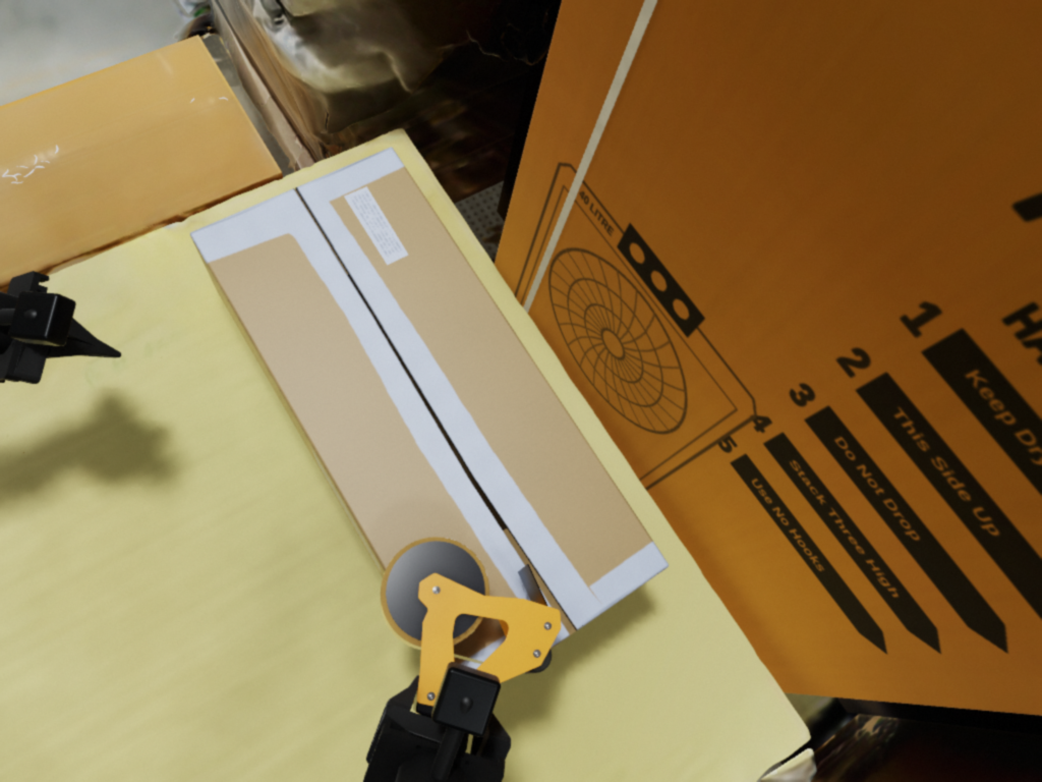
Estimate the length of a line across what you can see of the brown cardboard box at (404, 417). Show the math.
Physical size ≈ 26.4 cm
Opposite edges: (321, 473), (520, 341)
Size in pixels = √((520 − 321)² + (473 − 341)²) = 239 px
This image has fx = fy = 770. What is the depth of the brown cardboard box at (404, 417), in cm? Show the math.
Distance = focal length × physical size / size in pixels = 770 × 26.4 / 239 = 85.1 cm
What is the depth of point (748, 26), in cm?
50.3
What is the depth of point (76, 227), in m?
1.38
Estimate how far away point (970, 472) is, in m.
0.55
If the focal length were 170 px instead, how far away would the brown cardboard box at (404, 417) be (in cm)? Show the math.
Distance = focal length × physical size / size in pixels = 170 × 26.4 / 239 = 18.8 cm
